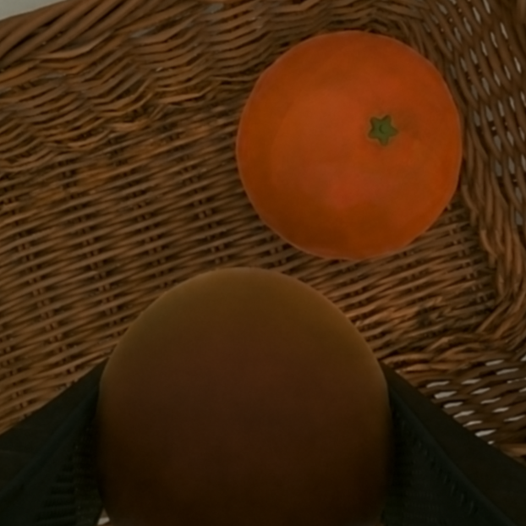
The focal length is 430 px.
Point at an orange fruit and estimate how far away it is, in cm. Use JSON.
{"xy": [363, 102], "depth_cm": 11.7}
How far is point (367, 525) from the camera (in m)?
0.079
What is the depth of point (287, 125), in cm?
12.0
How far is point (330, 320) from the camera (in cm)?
9.1
